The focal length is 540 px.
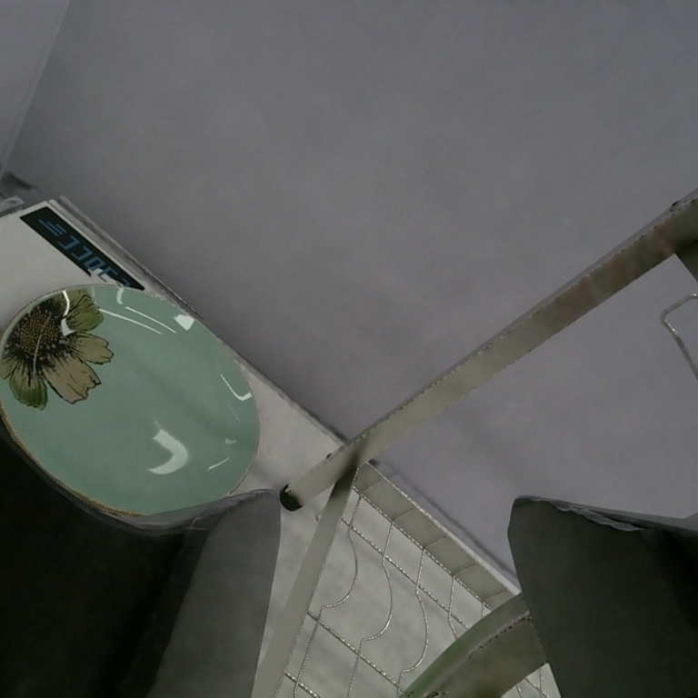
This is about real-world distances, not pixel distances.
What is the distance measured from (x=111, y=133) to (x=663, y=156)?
459 mm

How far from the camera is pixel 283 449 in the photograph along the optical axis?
19.82 inches

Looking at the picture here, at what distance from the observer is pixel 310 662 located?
15.57 inches

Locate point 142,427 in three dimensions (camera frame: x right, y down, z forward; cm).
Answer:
(-15.6, 5.9, 40.9)

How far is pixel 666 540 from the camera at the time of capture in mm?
69

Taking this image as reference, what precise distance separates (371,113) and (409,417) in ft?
0.790

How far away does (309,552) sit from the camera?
1.252ft

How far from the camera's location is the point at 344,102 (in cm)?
42.9

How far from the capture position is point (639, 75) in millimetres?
377

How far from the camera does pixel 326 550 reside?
1.184 ft

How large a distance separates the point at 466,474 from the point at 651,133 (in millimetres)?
368

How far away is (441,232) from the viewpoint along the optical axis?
0.465 metres

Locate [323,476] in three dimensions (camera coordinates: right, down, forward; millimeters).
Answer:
(-21, 104, 441)

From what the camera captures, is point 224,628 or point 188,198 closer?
point 224,628

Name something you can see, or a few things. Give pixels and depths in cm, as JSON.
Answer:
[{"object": "silver metal dish rack", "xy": [508, 662], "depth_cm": 17.0}]

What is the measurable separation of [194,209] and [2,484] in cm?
51.2

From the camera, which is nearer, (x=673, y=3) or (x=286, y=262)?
(x=673, y=3)

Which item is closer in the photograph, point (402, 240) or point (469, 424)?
point (402, 240)
